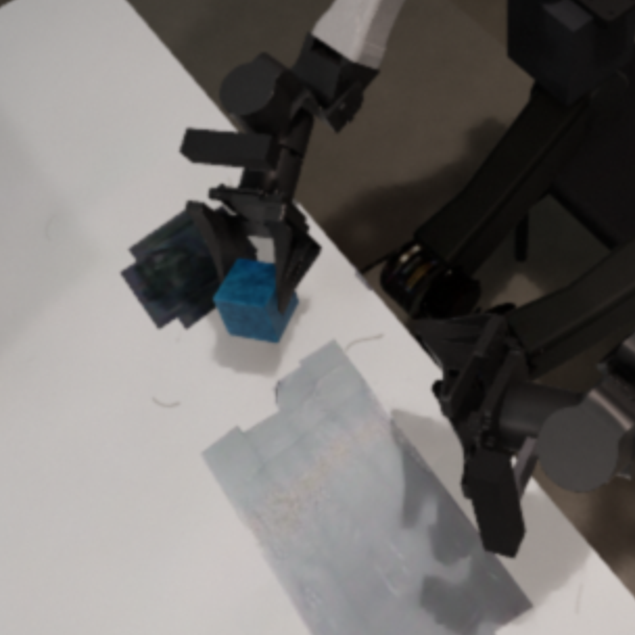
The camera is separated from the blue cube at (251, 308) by 851 mm.
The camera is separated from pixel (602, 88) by 1244 mm.
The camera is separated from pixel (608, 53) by 1190 mm.
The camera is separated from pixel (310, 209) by 1953 mm.
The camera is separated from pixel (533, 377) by 1210 mm.
